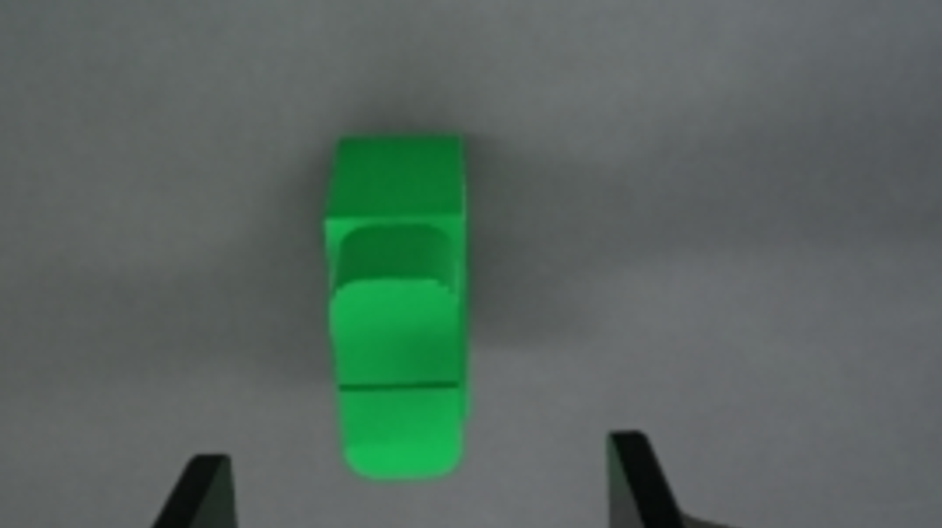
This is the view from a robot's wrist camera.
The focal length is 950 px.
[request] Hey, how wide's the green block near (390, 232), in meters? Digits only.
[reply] 0.028
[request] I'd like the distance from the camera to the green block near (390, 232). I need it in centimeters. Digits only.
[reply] 20.7
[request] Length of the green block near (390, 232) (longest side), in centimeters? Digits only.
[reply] 8.1
